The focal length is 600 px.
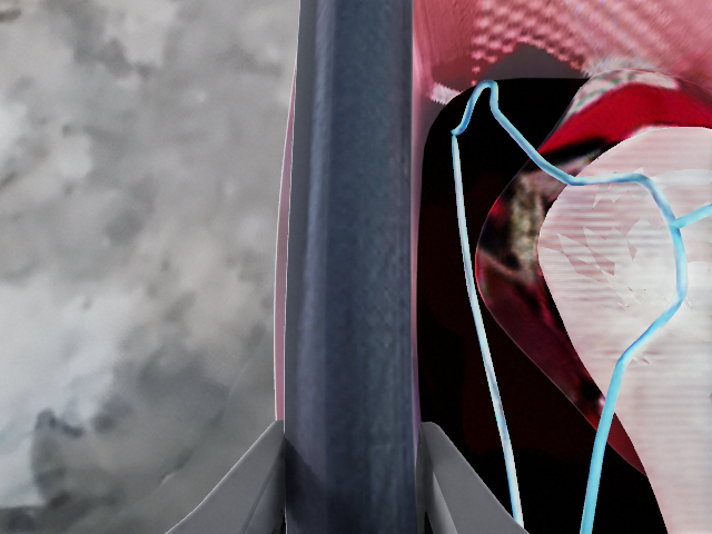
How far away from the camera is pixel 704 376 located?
33.1cm

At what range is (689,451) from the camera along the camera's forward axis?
1.072 feet

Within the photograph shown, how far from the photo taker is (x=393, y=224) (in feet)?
0.29

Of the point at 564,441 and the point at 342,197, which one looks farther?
the point at 564,441

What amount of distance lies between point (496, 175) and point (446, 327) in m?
0.12

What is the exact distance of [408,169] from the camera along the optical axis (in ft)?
0.30

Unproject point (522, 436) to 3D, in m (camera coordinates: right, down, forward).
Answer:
(0.118, 0.120, 0.424)

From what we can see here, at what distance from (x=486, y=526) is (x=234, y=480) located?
0.110 feet

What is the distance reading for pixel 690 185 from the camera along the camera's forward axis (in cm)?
35.7

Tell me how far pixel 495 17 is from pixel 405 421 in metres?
0.37

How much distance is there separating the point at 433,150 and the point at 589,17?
0.14 m

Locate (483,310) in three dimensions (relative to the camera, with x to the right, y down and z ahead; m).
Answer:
(0.094, 0.033, 0.443)

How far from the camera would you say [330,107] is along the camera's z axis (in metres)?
0.09

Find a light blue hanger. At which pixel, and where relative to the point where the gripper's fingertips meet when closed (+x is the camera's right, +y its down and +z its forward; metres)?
(658, 195), offset (0.162, -0.071, 0.212)

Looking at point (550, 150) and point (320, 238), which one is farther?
point (550, 150)

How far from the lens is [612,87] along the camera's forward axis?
0.41 m

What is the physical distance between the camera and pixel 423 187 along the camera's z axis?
465 millimetres

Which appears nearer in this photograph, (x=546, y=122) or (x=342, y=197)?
(x=342, y=197)
